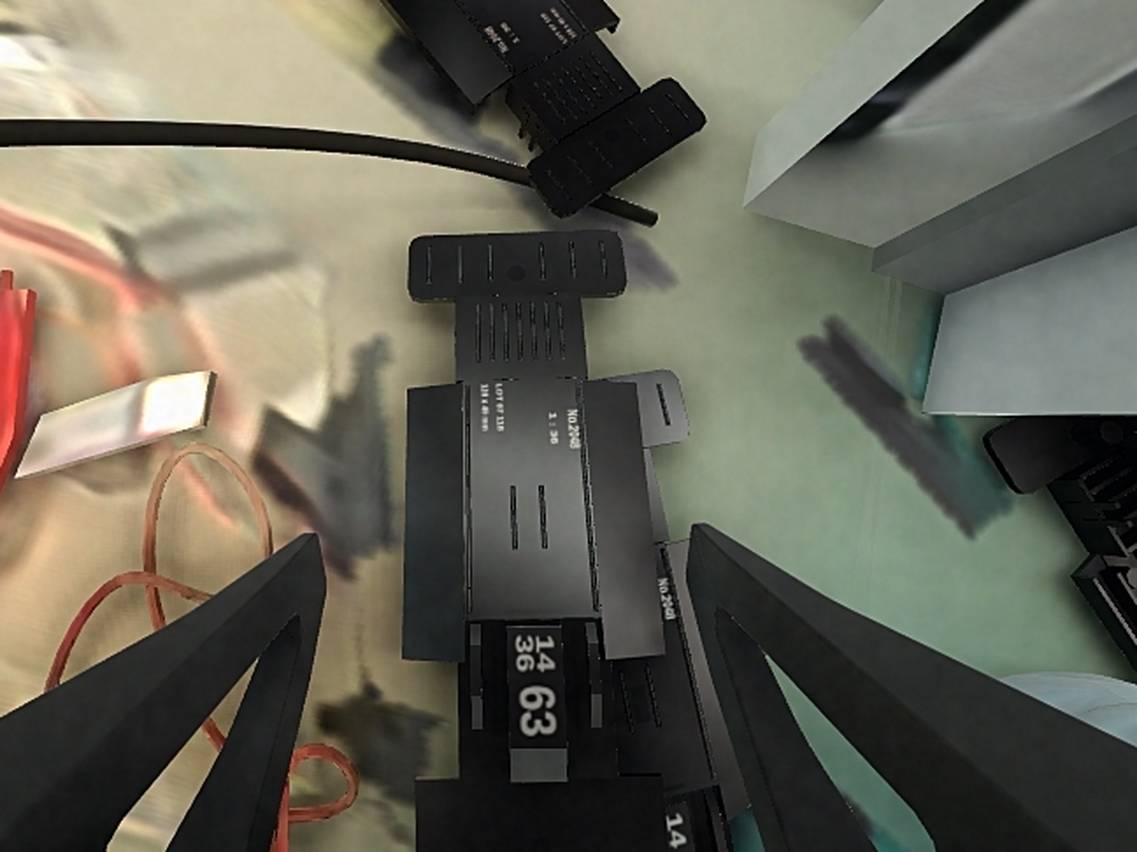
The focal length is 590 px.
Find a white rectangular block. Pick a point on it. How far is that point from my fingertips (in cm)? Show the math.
Where the fingertips would meet: at (503, 554), depth ≈ 11.4 cm
White rectangular block: at (183, 412), depth ≈ 13.1 cm
Forward = object depth - fingertip depth = 13.1 - 11.4 = 1.7 cm
Right of the fingertips ≈ -7.1 cm
Down from the fingertips ≈ -2.6 cm
Straight-line distance = sqrt(forward^2 + right^2 + down^2) = sqrt(1.7^2 + (-7.1)^2 + (-2.6)^2) = 7.7 cm
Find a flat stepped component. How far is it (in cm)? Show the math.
Pixel: (513, 579)
Opposite edges: (403, 544), (652, 540)
Apparent size = sqrt((652 - 403)^2 + (544 - 540)^2) = 249 px
Actual size ≈ 4.9 cm
Depth = focal length * actual size / apparent size = 590 * 4.9 / 249 = 11.6 cm
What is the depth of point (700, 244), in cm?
15.8
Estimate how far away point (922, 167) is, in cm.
12.9
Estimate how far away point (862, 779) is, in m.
0.132
